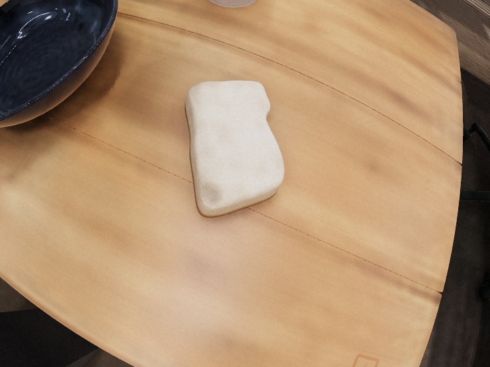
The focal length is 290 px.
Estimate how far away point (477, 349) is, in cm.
72.7
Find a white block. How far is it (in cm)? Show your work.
Position in the image: (228, 165)
Edges: (189, 152), (276, 140)
Apparent size = √((276 − 189)² + (152 − 140)²) = 88 px
Actual size ≈ 6.7 cm
Distance = focal length × actual size ÷ apparent size = 290 × 6.7 ÷ 88 = 22.1 cm
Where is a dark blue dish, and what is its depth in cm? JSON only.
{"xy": [40, 60], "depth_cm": 23.2}
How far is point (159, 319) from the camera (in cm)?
19.7
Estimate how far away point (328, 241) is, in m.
0.230
